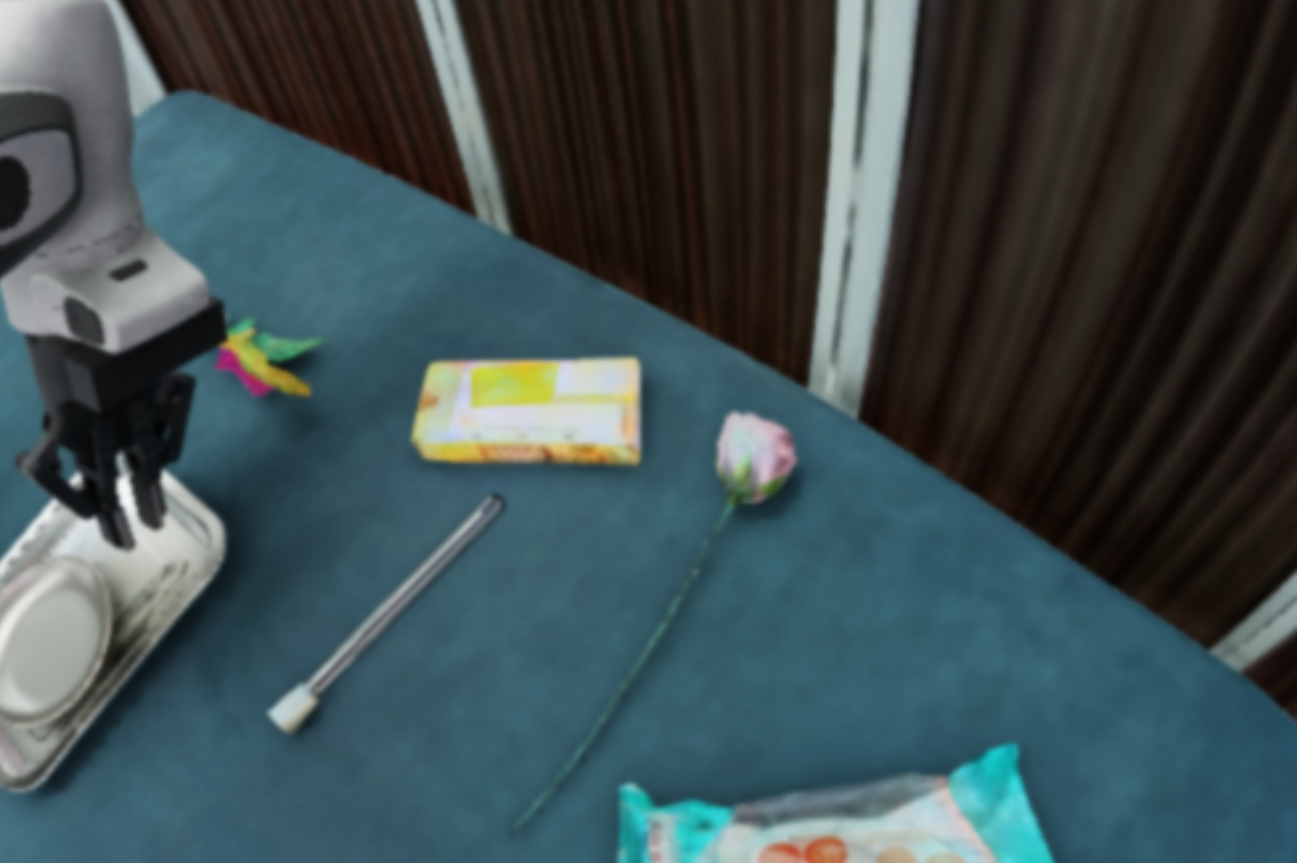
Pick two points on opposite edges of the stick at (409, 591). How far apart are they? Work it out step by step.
Real size ≈ 16.8 cm
Edges: (309, 692), (504, 497)
Size in pixels = √((504 - 309)² + (692 - 497)²) = 276 px
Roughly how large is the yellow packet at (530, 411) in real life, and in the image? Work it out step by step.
Real size ≈ 14.8 cm
Edges: (418, 411), (639, 411)
Size in pixels = 639 - 418 = 221 px
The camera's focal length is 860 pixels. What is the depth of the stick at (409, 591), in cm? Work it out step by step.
Distance = focal length × real size / size in pixels = 860 × 16.8 / 276 = 52.3 cm
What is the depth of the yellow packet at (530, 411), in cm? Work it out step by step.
Distance = focal length × real size / size in pixels = 860 × 14.8 / 221 = 57.6 cm
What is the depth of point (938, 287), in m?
0.517
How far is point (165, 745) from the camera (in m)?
0.504
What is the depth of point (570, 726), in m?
0.467
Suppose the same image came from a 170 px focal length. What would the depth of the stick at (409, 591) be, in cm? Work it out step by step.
Distance = focal length × real size / size in pixels = 170 × 16.8 / 276 = 10.3 cm
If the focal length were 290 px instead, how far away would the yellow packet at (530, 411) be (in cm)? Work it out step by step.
Distance = focal length × real size / size in pixels = 290 × 14.8 / 221 = 19.4 cm
